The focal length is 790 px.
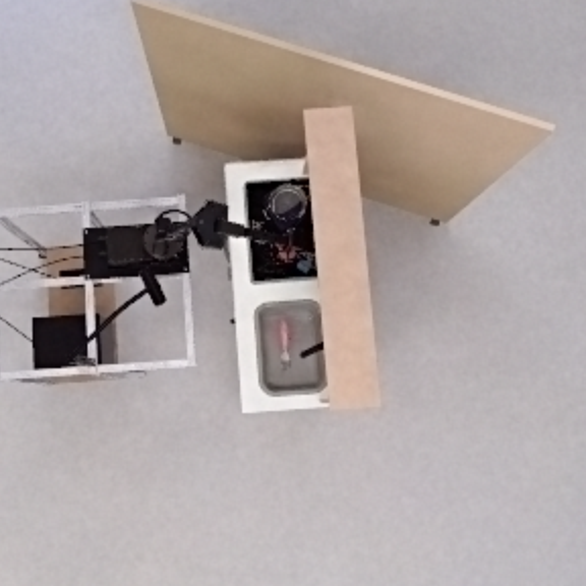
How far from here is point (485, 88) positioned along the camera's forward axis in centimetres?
292.4

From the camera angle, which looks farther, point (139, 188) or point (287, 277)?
point (139, 188)

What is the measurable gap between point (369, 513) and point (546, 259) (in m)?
1.078

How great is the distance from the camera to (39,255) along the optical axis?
270.0 centimetres

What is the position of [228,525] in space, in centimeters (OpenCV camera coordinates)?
(-21.5, 77.9, 265.9)

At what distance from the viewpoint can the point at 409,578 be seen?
2.677 m

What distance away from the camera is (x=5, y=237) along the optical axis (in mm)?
2736

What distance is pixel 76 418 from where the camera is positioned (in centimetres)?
267.1

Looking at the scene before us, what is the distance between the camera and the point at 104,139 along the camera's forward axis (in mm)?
2806

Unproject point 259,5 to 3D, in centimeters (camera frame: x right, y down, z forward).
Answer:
(-12.4, -106.2, 291.2)

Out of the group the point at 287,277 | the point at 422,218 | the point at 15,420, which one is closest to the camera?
the point at 287,277

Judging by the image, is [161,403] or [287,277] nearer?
[287,277]

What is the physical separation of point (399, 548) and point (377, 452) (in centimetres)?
31.9

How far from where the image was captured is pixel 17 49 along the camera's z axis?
2829mm

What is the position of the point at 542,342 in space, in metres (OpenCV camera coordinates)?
(0.859, 0.172, 2.812)

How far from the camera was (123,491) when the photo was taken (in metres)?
2.650

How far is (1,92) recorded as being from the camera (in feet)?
9.200

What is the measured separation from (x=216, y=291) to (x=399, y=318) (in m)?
0.643

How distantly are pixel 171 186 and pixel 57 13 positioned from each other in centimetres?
78.3

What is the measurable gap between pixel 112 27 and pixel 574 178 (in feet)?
5.763

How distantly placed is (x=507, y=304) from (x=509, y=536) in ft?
2.559

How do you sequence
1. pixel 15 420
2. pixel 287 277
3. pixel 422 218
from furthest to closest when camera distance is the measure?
pixel 422 218
pixel 15 420
pixel 287 277
